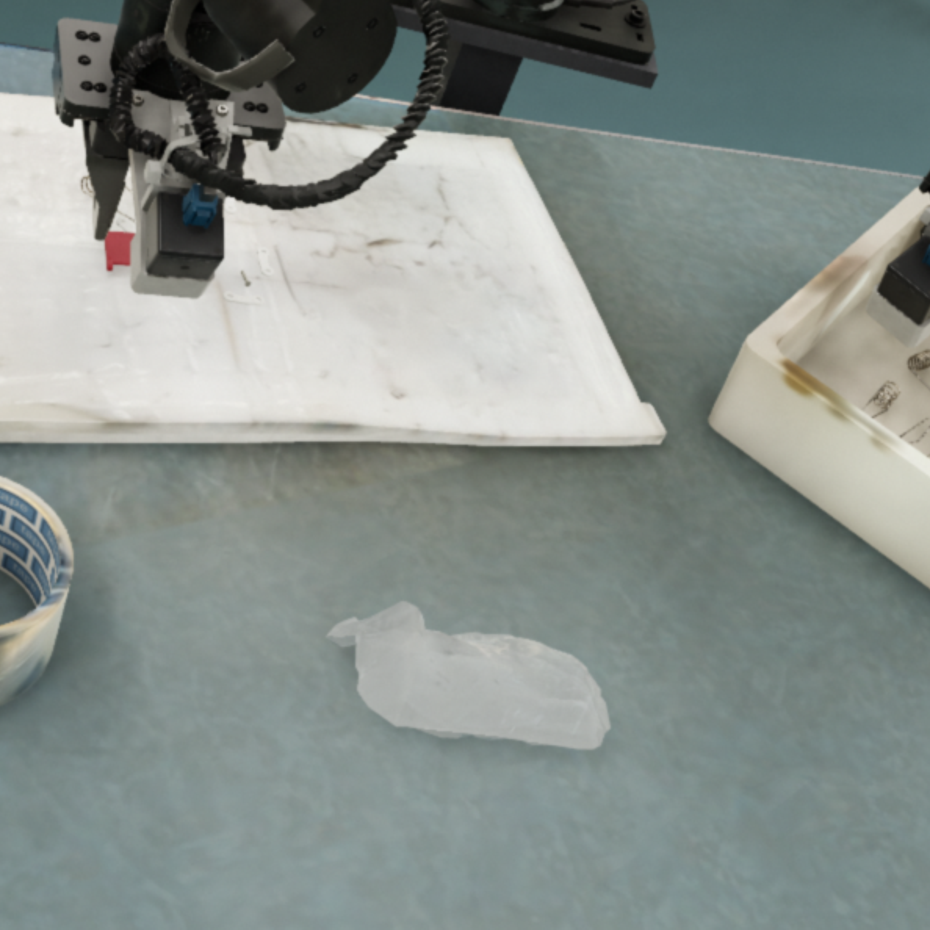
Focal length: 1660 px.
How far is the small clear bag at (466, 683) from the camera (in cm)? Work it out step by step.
True size ≈ 12.4 cm
Opposite edges: (332, 642), (610, 727)
Apparent size = √((610 − 332)² + (727 − 642)²) = 291 px
Distance = focal length × true size / apparent size = 1660 × 12.4 / 291 = 70.7 cm
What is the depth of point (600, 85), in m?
2.558
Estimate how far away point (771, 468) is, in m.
0.870
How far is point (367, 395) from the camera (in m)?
0.821
